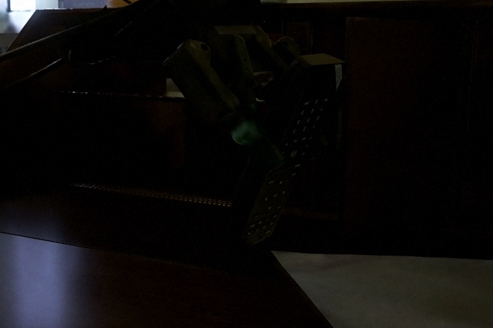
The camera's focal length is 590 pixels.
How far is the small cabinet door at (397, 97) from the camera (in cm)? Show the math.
Physical span ≈ 22.2 cm
Edge pixels: (388, 233), (403, 20)
Apparent span = √((403 - 388)² + (233 - 20)²) = 214 px
Depth = focal length × physical span / apparent span = 590 × 22.2 / 214 = 61.2 cm
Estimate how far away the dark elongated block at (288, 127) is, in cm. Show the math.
Physical span ≈ 16.5 cm
Edge pixels: (231, 254), (322, 53)
Apparent span = √((322 - 231)² + (254 - 53)²) = 221 px
Depth = focal length × physical span / apparent span = 590 × 16.5 / 221 = 44.0 cm
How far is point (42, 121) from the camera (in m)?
0.871
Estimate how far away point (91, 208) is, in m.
0.734
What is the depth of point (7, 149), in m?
0.811
